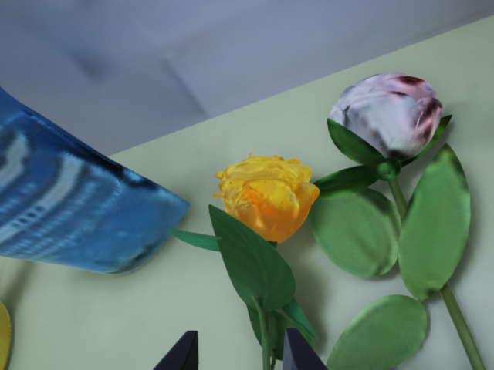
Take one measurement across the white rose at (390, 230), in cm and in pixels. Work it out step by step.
True size ≈ 12.3 cm
Edges: (376, 74), (403, 361)
Apparent size = √((403 − 376)² + (361 − 74)²) = 288 px
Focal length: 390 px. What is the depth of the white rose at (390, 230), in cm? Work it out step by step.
Distance = focal length × true size / apparent size = 390 × 12.3 / 288 = 16.7 cm
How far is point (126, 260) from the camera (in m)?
0.246
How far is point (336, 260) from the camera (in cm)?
18.2
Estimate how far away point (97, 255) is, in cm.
23.5
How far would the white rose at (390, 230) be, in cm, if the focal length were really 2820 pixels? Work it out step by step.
Distance = focal length × true size / apparent size = 2820 × 12.3 / 288 = 120.4 cm
